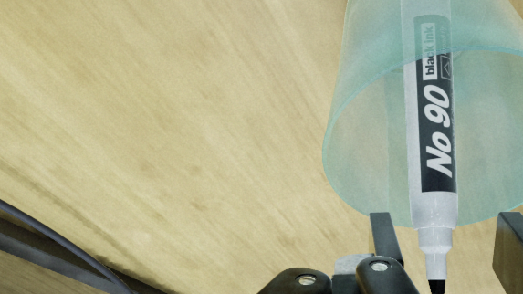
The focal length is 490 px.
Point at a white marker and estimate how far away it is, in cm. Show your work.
Position in the image: (423, 177)
Edge pixels: (409, 181), (457, 179)
Size in pixels = √((457 − 409)² + (181 − 179)²) = 48 px
True size ≈ 1.6 cm
Depth = focal length × true size / size in pixels = 490 × 1.6 / 48 = 16.3 cm
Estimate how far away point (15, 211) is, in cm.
27.6
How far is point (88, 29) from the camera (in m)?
0.212
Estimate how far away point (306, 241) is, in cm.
33.7
